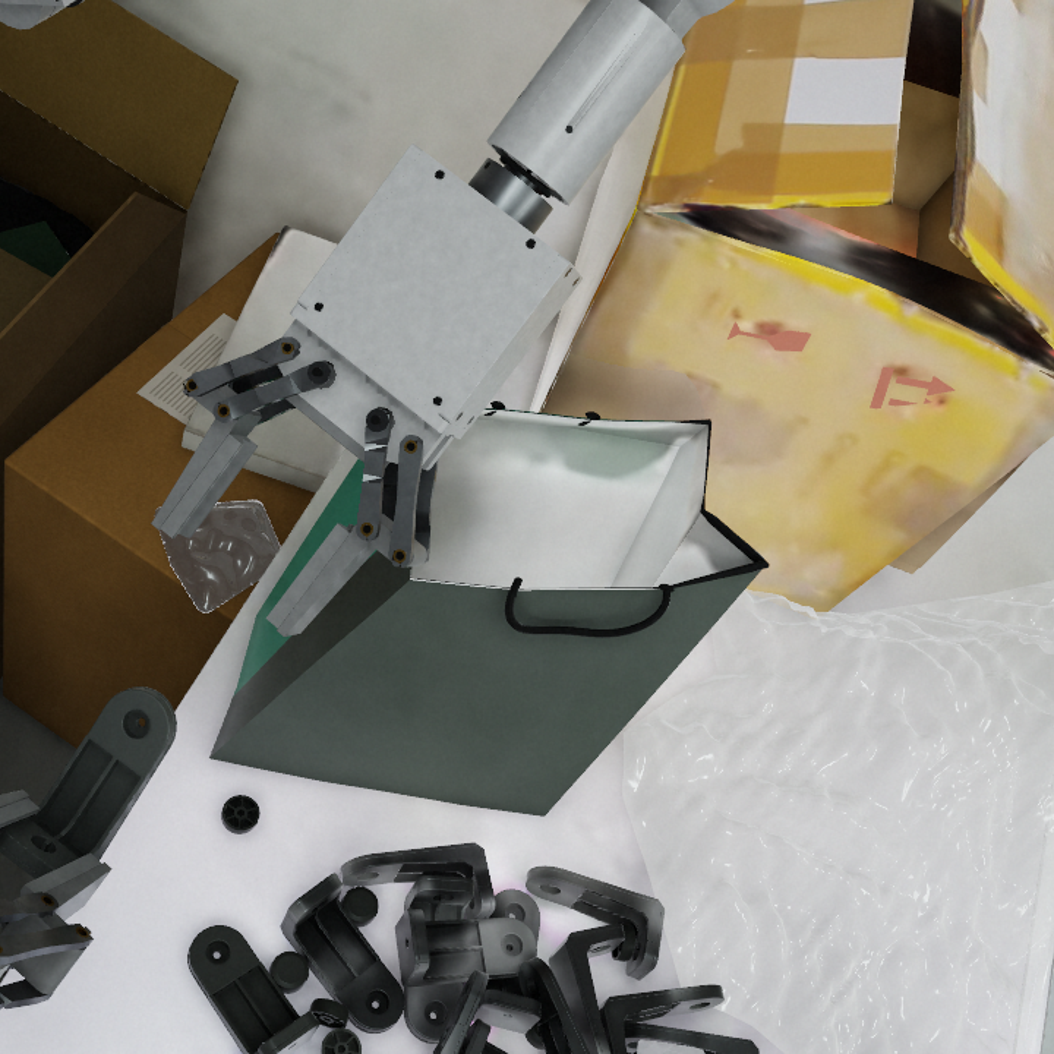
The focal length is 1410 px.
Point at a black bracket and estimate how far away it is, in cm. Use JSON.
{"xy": [548, 883], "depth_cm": 86.7}
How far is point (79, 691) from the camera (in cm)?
152.0
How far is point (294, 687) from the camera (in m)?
0.82
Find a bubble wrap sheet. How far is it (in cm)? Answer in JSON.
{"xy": [876, 927], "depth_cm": 89.2}
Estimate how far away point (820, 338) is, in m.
0.87
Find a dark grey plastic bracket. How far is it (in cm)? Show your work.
Pixel: (111, 759)
Opposite edges: (27, 873), (169, 701)
Span in pixels = sqrt((169 - 27)**2 + (873 - 701)**2) = 223 px
Real span ~ 9.4 cm
Distance from the camera = focal length * real span / span in pixels = 1410 * 9.4 / 223 = 59.4 cm
